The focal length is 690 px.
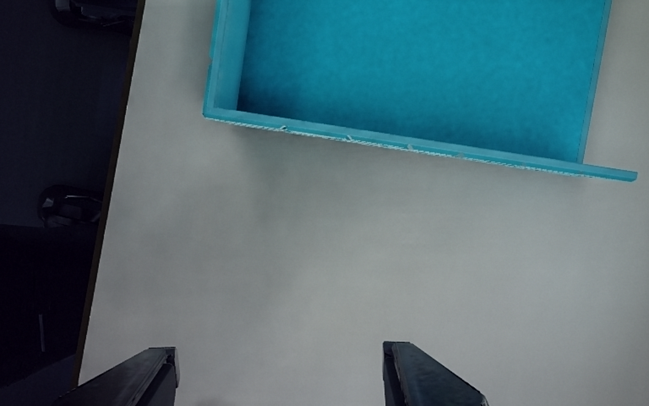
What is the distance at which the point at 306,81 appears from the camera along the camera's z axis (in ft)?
0.475

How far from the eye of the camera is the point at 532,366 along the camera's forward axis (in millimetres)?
153

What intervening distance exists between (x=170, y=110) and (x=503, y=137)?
0.071m

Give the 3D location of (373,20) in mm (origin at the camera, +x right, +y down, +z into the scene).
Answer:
(10, -38, 144)

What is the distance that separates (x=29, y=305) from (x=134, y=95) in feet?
0.833

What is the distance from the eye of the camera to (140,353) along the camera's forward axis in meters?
0.083

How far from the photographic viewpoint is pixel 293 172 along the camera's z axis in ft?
0.488

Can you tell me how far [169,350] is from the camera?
0.085 m

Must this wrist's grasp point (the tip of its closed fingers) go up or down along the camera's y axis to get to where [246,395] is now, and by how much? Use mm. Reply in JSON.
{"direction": "down", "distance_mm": 24}

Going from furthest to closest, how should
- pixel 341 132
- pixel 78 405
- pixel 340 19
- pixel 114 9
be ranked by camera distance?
pixel 114 9
pixel 340 19
pixel 341 132
pixel 78 405

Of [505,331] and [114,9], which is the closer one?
[505,331]

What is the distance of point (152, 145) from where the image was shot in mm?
148

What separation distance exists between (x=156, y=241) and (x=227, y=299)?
2.0 cm

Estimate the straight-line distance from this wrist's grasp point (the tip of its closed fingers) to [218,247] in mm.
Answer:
63

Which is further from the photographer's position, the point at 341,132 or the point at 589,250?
the point at 589,250

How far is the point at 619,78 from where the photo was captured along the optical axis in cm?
14.8

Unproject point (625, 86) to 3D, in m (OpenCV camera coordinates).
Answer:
(0.064, -0.025, 0.148)

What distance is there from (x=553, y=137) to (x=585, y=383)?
5.5cm

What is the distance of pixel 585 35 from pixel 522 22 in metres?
0.013

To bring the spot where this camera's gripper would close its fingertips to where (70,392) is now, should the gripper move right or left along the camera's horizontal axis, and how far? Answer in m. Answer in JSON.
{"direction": "left", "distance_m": 0.021}

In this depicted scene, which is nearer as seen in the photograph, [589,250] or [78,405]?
[78,405]

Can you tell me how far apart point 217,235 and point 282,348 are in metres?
0.028

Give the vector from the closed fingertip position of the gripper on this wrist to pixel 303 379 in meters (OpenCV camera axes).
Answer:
(0.001, 0.021, 0.062)

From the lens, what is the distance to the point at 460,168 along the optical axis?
0.149 m

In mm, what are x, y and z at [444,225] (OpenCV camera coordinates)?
(26, 5, 150)

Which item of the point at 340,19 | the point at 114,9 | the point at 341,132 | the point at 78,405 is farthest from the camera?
the point at 114,9

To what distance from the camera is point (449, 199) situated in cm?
15.0
